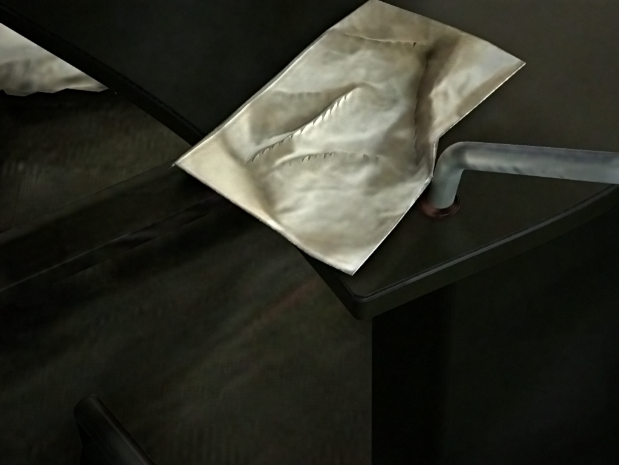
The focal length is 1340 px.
the surface at (472, 225) depth value ... 0.595 m
the surface at (461, 393)/the crumpled paper towel at (330, 122) closer to camera ... the crumpled paper towel at (330, 122)
camera depth of the surface at (346, 456) ... 1.325 m
extra camera distance the surface at (60, 414) compared to the surface at (440, 277) ... 0.783 m
depth at the surface at (62, 225) ... 1.432 m
the surface at (11, 430) observed depth ... 1.360 m
direct distance the surface at (472, 225)–the surface at (440, 277) ... 0.028 m
